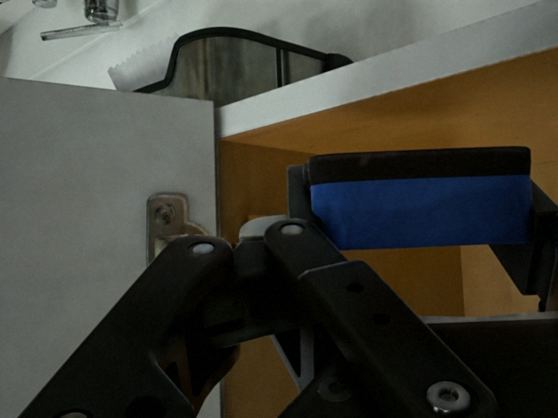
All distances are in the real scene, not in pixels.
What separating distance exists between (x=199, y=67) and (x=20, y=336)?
334 millimetres

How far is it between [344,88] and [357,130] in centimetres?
6.1

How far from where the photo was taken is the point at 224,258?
11.7 cm

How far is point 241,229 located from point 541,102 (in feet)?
0.715

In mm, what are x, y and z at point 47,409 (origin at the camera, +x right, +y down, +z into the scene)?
(-31, 27, 81)

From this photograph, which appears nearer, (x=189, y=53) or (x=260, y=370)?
(x=260, y=370)

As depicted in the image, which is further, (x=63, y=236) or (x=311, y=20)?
(x=311, y=20)

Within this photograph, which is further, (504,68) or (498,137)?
(498,137)

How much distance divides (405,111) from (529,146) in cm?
15.9

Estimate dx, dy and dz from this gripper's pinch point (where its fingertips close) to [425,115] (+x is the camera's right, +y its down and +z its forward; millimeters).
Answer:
(44, -44, 142)

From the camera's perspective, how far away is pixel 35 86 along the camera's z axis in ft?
0.989

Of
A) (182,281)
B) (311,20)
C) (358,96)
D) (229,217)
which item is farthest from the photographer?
(311,20)

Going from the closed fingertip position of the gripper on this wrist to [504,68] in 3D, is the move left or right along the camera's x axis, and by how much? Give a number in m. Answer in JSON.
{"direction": "right", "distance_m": 0.057}

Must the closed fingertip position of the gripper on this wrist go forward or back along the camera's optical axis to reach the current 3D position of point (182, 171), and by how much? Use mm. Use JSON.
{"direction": "forward", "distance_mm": 162}

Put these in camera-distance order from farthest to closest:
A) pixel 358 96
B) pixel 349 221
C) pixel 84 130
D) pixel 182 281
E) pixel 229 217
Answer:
pixel 229 217 → pixel 84 130 → pixel 358 96 → pixel 349 221 → pixel 182 281

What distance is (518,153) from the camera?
135 mm

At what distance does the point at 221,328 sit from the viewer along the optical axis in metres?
0.124

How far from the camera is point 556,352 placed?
91 millimetres

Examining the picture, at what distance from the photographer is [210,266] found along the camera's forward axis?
11.3 cm

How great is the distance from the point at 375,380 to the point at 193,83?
50.6 cm

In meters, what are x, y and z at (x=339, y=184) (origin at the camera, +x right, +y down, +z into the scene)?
(0.014, -0.005, 0.134)

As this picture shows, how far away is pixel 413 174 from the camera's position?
13.3 centimetres

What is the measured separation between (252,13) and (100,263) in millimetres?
578

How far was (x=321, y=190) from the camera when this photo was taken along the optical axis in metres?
0.136

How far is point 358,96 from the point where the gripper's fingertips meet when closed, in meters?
0.119

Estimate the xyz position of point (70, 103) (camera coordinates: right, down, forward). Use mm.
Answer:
(-107, -54, 309)

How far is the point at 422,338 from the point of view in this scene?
0.085 meters
